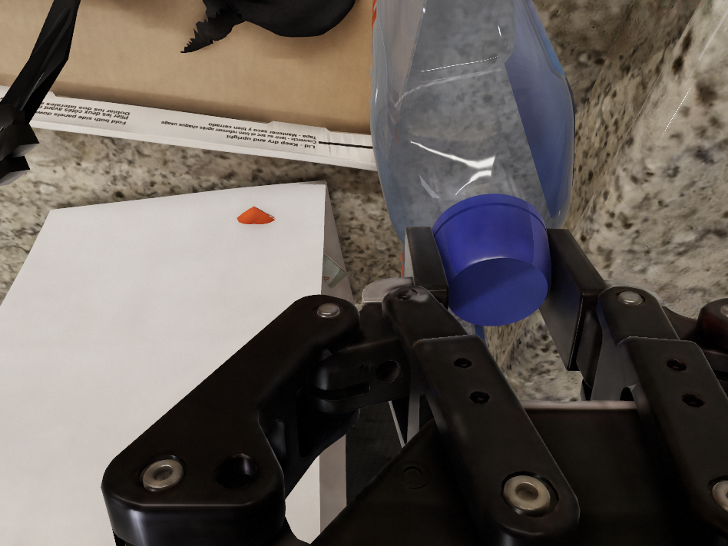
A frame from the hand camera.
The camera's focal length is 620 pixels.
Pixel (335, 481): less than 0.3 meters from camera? No.
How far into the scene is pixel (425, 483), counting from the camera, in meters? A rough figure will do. 0.08
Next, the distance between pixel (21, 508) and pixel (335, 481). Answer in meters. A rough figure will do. 0.20
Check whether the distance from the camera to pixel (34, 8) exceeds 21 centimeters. Yes.
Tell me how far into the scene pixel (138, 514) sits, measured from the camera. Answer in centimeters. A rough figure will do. 8
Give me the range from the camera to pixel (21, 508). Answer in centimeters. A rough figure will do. 33
